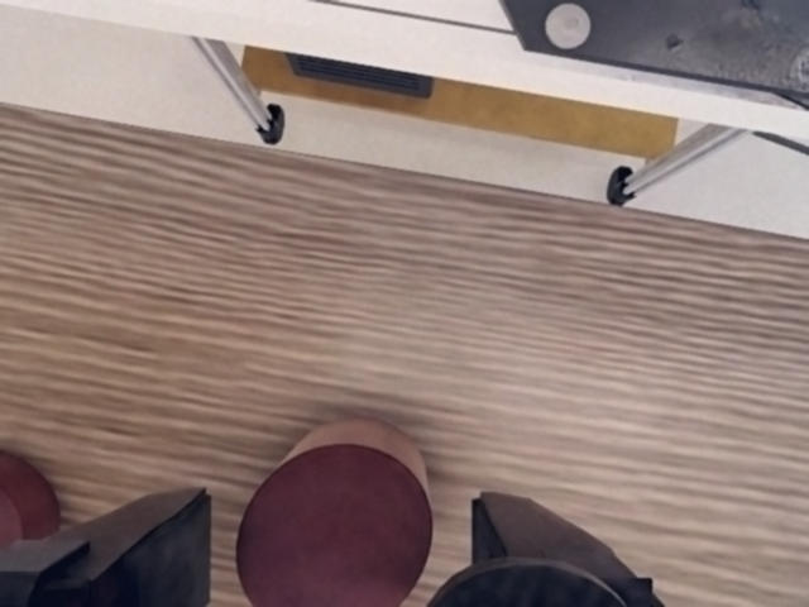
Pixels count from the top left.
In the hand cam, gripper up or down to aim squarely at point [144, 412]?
up
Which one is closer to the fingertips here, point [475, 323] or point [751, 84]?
point [475, 323]
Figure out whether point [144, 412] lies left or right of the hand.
left
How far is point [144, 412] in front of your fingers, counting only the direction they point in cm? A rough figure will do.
4
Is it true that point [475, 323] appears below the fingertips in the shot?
no
